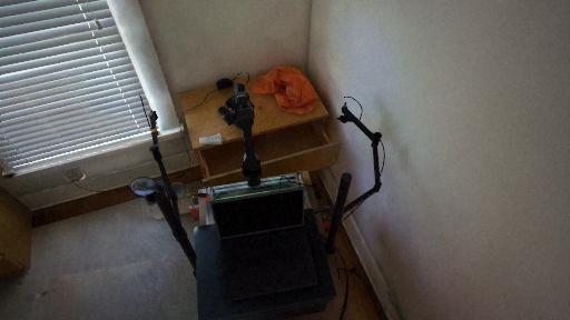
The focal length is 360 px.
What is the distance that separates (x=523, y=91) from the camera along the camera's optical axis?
907 millimetres

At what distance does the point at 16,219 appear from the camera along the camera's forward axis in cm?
234.9

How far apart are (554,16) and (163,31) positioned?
171.8 centimetres

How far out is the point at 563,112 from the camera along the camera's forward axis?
82.2 centimetres

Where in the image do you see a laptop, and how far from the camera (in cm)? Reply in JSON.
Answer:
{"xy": [269, 251], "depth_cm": 142.2}

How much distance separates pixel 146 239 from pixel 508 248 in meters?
2.135

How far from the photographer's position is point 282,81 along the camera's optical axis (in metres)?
2.164

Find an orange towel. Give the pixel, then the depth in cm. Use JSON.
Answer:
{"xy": [293, 83], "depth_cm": 210.8}

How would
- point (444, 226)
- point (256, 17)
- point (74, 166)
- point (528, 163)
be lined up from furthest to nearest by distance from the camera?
1. point (74, 166)
2. point (256, 17)
3. point (444, 226)
4. point (528, 163)

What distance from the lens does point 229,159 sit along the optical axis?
7.189ft

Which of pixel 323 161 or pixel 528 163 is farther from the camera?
pixel 323 161

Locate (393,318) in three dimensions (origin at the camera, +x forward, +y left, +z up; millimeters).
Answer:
(2100, -632, -924)

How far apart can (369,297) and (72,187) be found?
2.149 m

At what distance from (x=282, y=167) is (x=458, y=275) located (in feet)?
3.353

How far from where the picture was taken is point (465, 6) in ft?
3.323

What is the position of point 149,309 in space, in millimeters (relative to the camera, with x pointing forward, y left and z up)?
(2185, 819, -907)

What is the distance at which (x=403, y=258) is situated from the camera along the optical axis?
1.811 meters

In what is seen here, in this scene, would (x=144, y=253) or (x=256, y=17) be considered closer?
(x=256, y=17)

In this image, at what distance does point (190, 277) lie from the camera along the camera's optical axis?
2.303 metres

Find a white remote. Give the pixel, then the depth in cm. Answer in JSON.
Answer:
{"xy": [205, 140], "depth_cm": 196.9}
